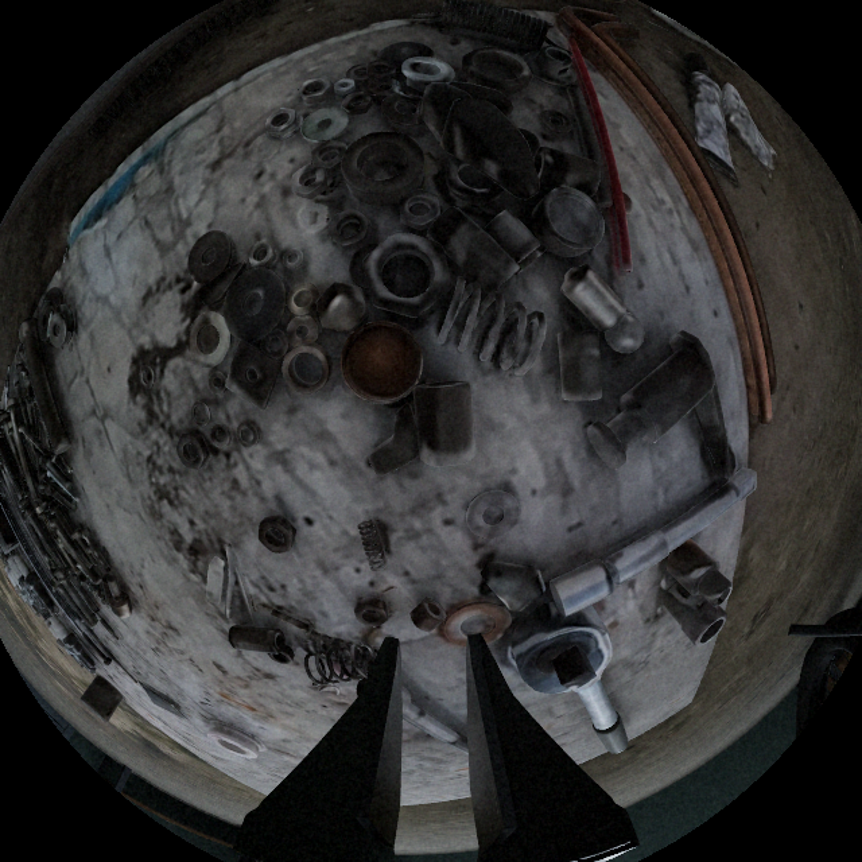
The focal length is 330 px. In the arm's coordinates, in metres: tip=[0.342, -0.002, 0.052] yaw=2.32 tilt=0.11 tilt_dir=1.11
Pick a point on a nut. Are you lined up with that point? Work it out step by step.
Nut: at (427, 620)
Going straight down, the gripper lands at: (432, 620)
Gap right in the picture ~ -0.003 m
Gap up in the picture ~ 0.000 m
Picture right, in the arm's axes = (cos(yaw), sin(yaw)) = (cos(2.32), sin(2.32)) = (-0.681, 0.732)
Picture up, in the arm's axes = (-sin(yaw), cos(yaw)) = (-0.732, -0.681)
Move = gap right * picture right + gap up * picture up = -0.003 * (-0.681, 0.732) + 0.000 * (-0.732, -0.681) = (0.002, -0.002) m
New position = tip + move = (0.342, -0.002) + (0.002, -0.002) = (0.344, -0.004) m
Distance to move = sqrt(0.002**2 + (-0.002)**2) = 0.003 m
Lined up (within 0.02 m)? 0.003 < 0.02, so yes
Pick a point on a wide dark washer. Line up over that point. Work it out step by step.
Wide dark washer: at (266, 326)
Going straight down, the gripper lands at: (432, 620)
Gap right in the picture ~ -0.054 m
Gap up in the picture ~ 0.109 m
Picture right, in the arm's axes = (cos(yaw), sin(yaw)) = (cos(2.32), sin(2.32)) = (-0.681, 0.732)
Picture up, in the arm's axes = (-sin(yaw), cos(yaw)) = (-0.732, -0.681)
Move = gap right * picture right + gap up * picture up = -0.054 * (-0.681, 0.732) + 0.109 * (-0.732, -0.681) = (-0.043, -0.114) m
New position = tip + move = (0.342, -0.002) + (-0.043, -0.114) = (0.299, -0.116) m
Distance to move = sqrt((-0.043)**2 + (-0.114)**2) = 0.122 m
Lined up already (within 0.02 m)? 0.122 >= 0.02, so no
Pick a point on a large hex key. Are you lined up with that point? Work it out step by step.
Large hex key: at (688, 163)
Going straight down, the gripper lands at: (432, 620)
Gap right in the picture ~ 0.106 m
Gap up in the picture ~ 0.189 m
Picture right, in the arm's axes = (cos(yaw), sin(yaw)) = (cos(2.32), sin(2.32)) = (-0.681, 0.732)
Picture up, in the arm's axes = (-sin(yaw), cos(yaw)) = (-0.732, -0.681)
Move = gap right * picture right + gap up * picture up = 0.106 * (-0.681, 0.732) + 0.189 * (-0.732, -0.681) = (-0.211, -0.051) m
New position = tip + move = (0.342, -0.002) + (-0.211, -0.051) = (0.131, -0.053) m
Distance to move = sqrt((-0.211)**2 + (-0.051)**2) = 0.217 m
Lined up (within 0.02 m)? 0.217 >= 0.02, so no
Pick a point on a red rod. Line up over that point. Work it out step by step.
Red rod: at (624, 235)
Going straight down, the gripper lands at: (432, 620)
Gap right in the picture ~ 0.067 m
Gap up in the picture ~ 0.145 m
Picture right, in the arm's axes = (cos(yaw), sin(yaw)) = (cos(2.32), sin(2.32)) = (-0.681, 0.732)
Picture up, in the arm's axes = (-sin(yaw), cos(yaw)) = (-0.732, -0.681)
Move = gap right * picture right + gap up * picture up = 0.067 * (-0.681, 0.732) + 0.145 * (-0.732, -0.681) = (-0.152, -0.050) m
New position = tip + move = (0.342, -0.002) + (-0.152, -0.050) = (0.190, -0.052) m
Distance to move = sqrt((-0.152)**2 + (-0.050)**2) = 0.160 m
Lined up already (within 0.02 m)? 0.160 >= 0.02, so no
